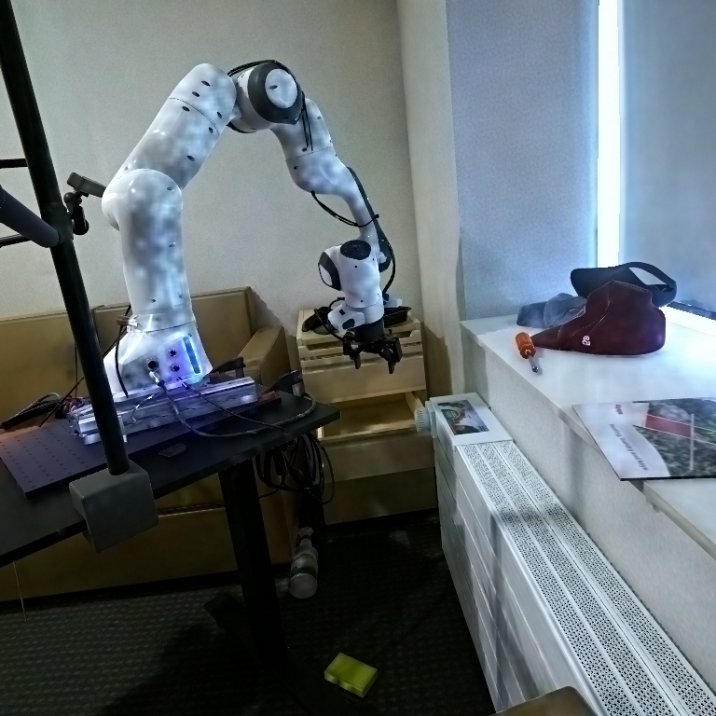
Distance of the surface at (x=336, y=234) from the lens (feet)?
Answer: Roughly 6.9 feet.
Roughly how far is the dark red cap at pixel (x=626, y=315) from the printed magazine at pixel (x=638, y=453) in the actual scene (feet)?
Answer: Roughly 1.5 feet.
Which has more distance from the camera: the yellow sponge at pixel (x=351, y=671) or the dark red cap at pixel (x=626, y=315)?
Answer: The yellow sponge.
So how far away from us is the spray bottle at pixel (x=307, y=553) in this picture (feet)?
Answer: Roughly 5.5 feet.
